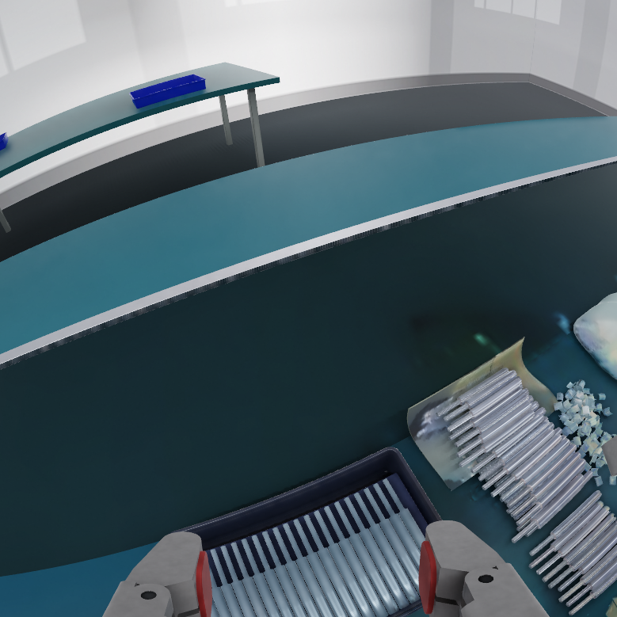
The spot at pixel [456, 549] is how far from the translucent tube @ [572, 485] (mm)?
368
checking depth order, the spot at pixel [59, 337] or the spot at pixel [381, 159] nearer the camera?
spot at pixel [59, 337]
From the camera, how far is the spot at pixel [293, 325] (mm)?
612
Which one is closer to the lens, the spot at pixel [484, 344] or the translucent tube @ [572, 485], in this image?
translucent tube @ [572, 485]
